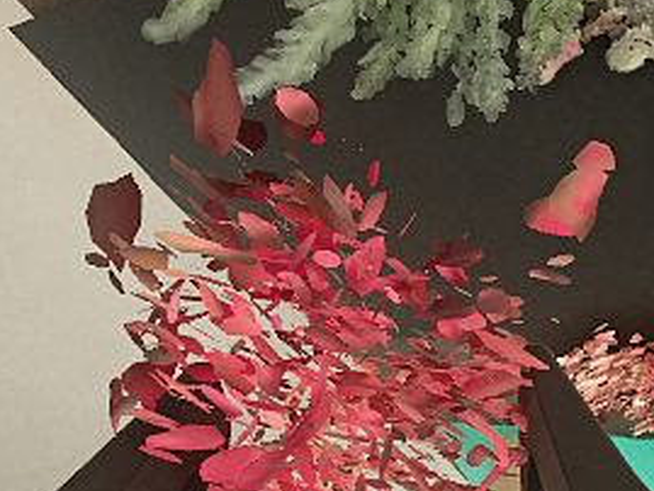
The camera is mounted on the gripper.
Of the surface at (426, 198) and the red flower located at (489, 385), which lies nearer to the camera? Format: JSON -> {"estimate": "red flower located at (489, 385)"}
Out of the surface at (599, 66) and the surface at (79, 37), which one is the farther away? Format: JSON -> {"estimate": "surface at (79, 37)"}
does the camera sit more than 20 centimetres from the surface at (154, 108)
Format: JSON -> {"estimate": true}
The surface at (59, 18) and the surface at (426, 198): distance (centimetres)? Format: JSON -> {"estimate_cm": 17.1}
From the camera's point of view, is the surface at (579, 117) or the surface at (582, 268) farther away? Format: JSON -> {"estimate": "surface at (582, 268)"}
